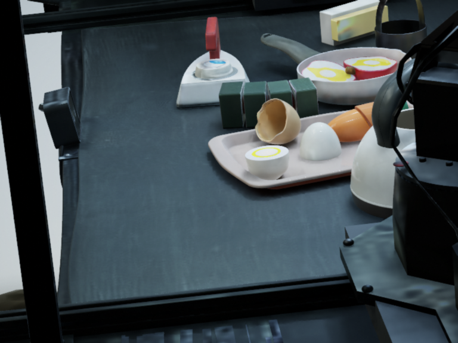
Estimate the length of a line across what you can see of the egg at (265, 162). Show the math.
Real size ≈ 3.8 cm
Opposite edges: (246, 162), (289, 162)
Apparent size = 289 - 246 = 43 px
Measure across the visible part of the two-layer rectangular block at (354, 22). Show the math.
Real size ≈ 2.7 cm
Opposite edges: (352, 12), (358, 35)
Apparent size = sqrt((358 - 352)^2 + (35 - 12)^2) = 24 px
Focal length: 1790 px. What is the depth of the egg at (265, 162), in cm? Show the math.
Depth = focal length * real size / apparent size = 1790 * 3.8 / 43 = 158.2 cm
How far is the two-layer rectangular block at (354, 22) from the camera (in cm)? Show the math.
Depth = focal length * real size / apparent size = 1790 * 2.7 / 24 = 201.4 cm
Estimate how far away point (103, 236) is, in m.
1.528
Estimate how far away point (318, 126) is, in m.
1.647
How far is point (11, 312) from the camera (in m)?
1.353
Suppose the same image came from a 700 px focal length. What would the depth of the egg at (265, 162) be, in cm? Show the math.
Depth = focal length * real size / apparent size = 700 * 3.8 / 43 = 61.9 cm
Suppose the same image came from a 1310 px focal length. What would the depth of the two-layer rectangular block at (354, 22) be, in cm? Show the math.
Depth = focal length * real size / apparent size = 1310 * 2.7 / 24 = 147.4 cm
